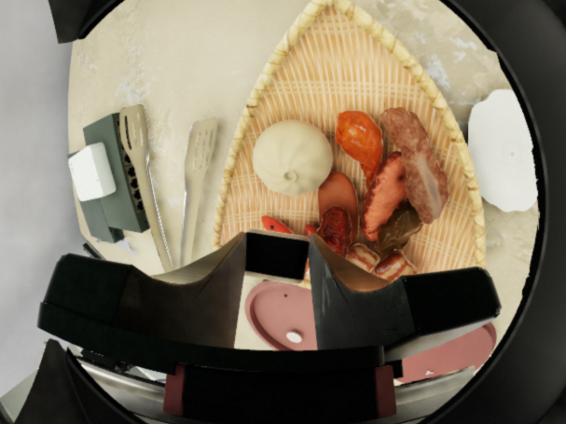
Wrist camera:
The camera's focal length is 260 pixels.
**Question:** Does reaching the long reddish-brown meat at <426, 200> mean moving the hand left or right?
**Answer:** right

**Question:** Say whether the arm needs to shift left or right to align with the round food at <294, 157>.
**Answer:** right

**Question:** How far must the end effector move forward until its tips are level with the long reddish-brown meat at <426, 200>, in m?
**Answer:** 0.008 m

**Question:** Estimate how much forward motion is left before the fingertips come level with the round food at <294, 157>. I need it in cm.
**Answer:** 4.4 cm

